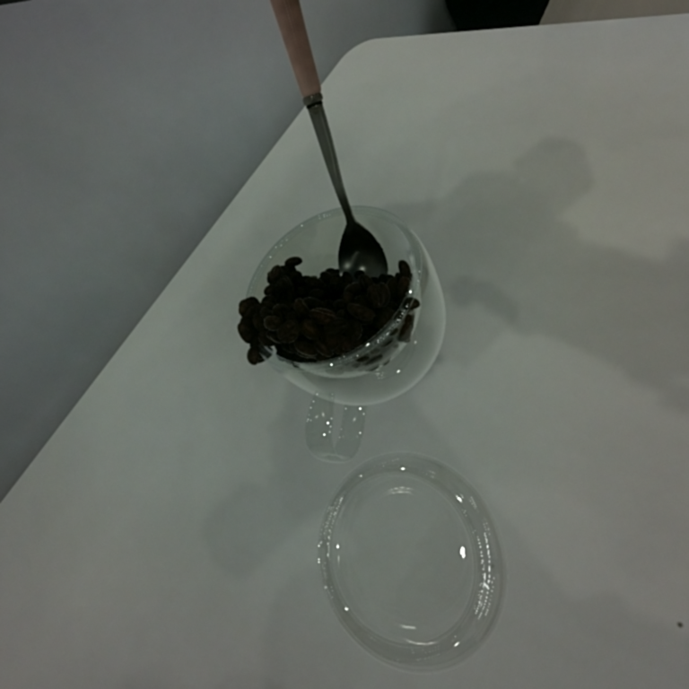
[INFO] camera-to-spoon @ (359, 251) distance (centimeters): 19
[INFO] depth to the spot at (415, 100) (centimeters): 31
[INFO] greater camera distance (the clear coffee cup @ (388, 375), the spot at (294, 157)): spot at (294, 157)
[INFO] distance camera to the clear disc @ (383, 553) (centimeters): 18
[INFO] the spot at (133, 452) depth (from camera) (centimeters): 28
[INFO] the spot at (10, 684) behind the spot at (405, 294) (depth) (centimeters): 9
